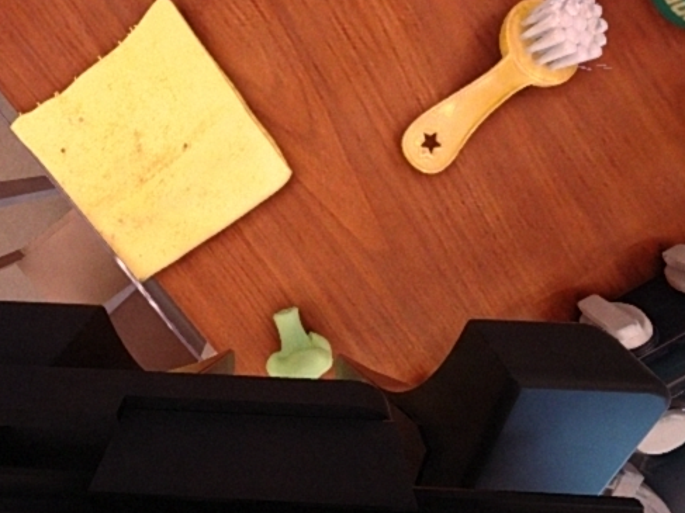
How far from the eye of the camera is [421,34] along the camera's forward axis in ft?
0.518

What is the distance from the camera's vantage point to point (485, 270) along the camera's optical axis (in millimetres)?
207

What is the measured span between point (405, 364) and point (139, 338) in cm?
43.2

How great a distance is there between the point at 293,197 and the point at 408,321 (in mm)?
97

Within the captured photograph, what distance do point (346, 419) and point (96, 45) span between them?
0.197 meters

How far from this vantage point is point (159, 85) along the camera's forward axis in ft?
0.450

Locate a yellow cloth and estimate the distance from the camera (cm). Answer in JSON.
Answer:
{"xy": [180, 186], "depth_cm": 15.5}

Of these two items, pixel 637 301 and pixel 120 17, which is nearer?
pixel 120 17

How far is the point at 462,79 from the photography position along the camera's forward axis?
0.169m

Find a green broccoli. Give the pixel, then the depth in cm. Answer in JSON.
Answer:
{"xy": [298, 357], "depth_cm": 17.8}

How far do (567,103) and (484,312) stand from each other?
0.118 metres

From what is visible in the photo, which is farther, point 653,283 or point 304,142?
point 653,283

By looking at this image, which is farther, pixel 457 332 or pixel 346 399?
pixel 457 332

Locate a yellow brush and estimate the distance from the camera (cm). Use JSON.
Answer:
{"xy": [538, 52], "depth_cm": 15.4}

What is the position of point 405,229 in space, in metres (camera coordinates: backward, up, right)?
(-0.192, 0.018, 0.031)

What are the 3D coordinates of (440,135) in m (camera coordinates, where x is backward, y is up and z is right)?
(-0.174, 0.064, 0.048)

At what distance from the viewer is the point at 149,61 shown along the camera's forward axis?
0.133m

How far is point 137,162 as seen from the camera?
0.485 feet

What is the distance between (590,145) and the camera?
19.1 centimetres

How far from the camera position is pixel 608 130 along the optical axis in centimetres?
19.0
